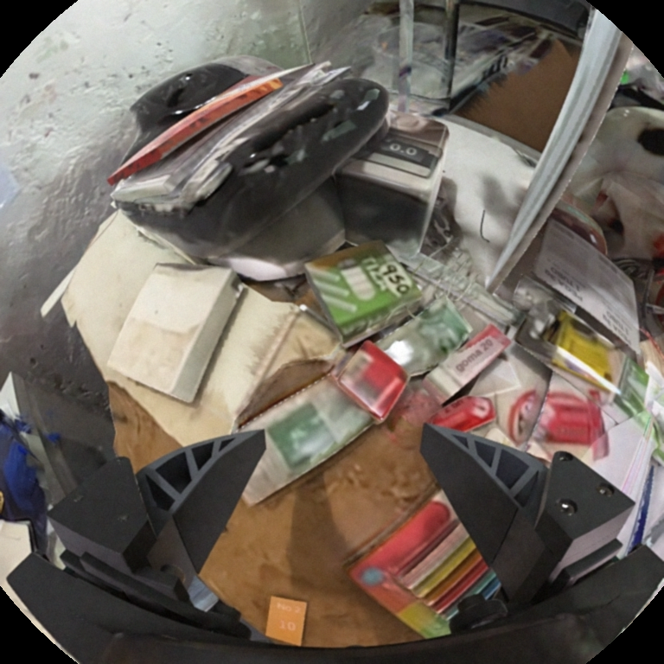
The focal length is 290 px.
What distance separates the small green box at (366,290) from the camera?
Approx. 20.5 cm.

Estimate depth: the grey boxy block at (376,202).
Approx. 19.5 cm.

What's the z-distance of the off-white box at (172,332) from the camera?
Approx. 19.1 cm.

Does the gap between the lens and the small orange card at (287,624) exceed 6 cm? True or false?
True.

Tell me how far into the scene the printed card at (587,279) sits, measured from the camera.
Approx. 17.8 cm.

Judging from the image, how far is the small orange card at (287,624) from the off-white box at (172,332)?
Approx. 23.0 cm.

